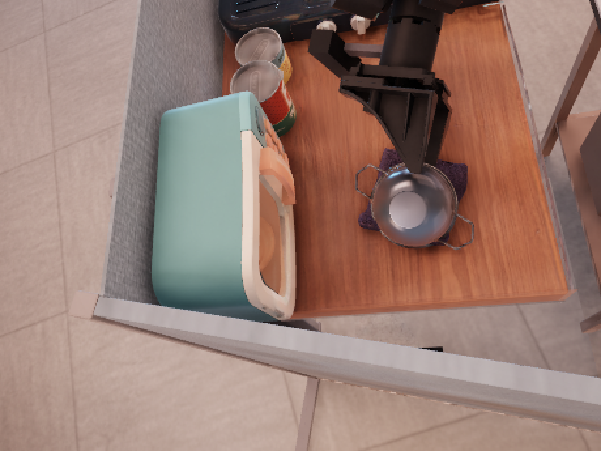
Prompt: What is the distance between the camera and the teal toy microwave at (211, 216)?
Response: 45.2 cm from the camera.

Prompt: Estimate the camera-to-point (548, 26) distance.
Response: I'd estimate 141.5 cm.

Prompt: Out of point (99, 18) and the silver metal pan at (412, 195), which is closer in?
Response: Looks like the silver metal pan at (412, 195).

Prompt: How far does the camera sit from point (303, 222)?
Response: Its depth is about 59.4 cm.

